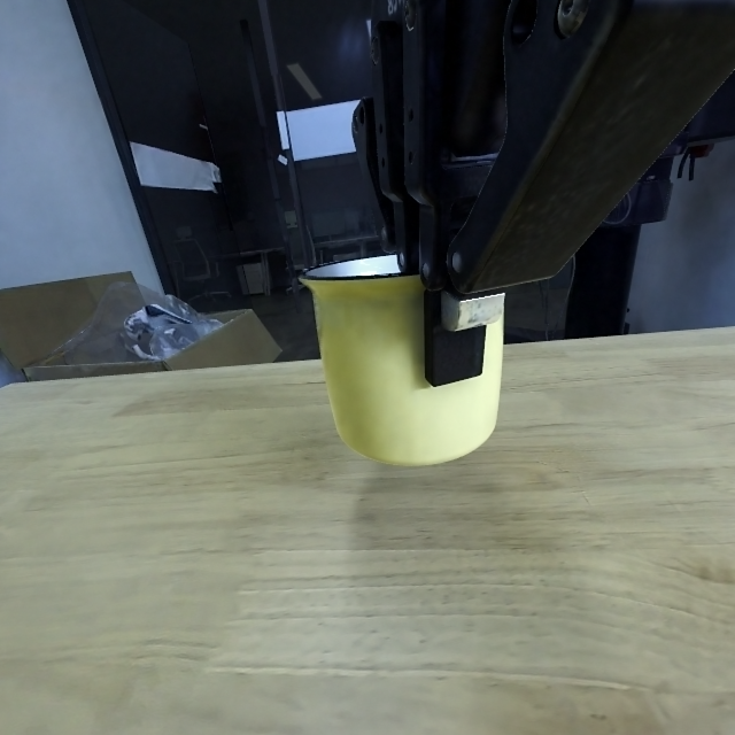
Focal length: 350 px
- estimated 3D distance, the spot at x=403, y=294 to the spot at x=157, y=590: 17 centimeters
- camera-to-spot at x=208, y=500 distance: 21 centimeters
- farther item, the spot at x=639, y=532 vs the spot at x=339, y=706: The spot at x=639, y=532
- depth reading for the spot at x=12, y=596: 17 centimeters
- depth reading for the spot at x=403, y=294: 12 centimeters
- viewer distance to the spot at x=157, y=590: 16 centimeters
